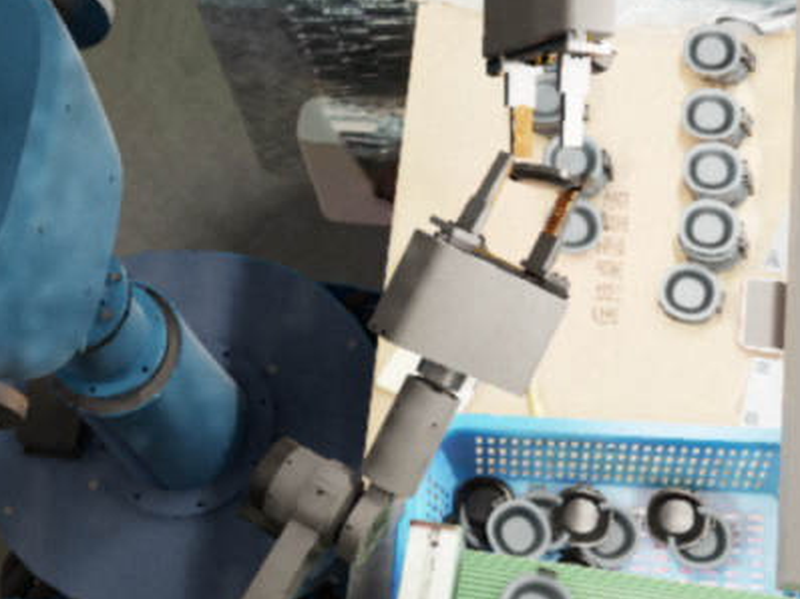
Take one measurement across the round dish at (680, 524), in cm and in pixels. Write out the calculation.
Real span ≈ 6.1 cm
Endpoints: (680, 486), (680, 548)
Span in the image = 548 − 486 = 62 px
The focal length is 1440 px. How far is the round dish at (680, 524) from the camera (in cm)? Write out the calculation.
Depth = focal length × real span / span in the image = 1440 × 6.1 / 62 = 141.7 cm
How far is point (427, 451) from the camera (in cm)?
108.6
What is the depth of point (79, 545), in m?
1.93
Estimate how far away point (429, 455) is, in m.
1.09
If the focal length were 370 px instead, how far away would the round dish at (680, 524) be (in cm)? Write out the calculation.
Depth = focal length × real span / span in the image = 370 × 6.1 / 62 = 36.4 cm
